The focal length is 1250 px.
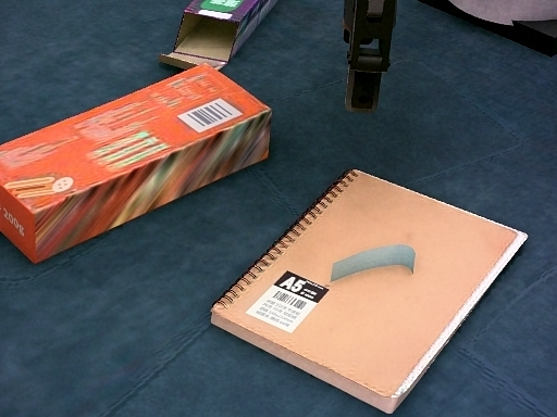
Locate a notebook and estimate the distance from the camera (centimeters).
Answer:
(458, 256), 94.4 centimeters

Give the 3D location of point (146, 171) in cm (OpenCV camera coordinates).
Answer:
(-10.2, -2.9, 96.4)

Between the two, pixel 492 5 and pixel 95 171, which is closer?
pixel 95 171

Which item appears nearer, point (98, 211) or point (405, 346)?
point (405, 346)

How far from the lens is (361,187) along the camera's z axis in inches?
39.70

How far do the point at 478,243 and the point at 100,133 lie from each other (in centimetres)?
30.9

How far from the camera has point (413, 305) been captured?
2.951ft

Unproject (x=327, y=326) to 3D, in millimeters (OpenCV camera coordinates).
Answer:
(35, 83, 879)

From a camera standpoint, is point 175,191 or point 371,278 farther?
point 175,191

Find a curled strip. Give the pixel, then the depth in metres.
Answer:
[379, 254], 0.923 metres

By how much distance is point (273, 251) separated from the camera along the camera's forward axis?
3.089 feet

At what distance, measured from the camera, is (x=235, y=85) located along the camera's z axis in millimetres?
1050

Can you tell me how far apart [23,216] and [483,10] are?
1.741 ft

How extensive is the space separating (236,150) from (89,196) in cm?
14.3

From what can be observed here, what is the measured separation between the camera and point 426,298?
0.906 metres

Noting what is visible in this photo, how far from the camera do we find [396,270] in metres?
0.929

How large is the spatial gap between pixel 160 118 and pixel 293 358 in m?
0.252

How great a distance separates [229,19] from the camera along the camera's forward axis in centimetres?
115.7

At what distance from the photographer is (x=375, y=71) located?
2.640 feet

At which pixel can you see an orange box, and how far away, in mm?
(136, 140), 983 mm
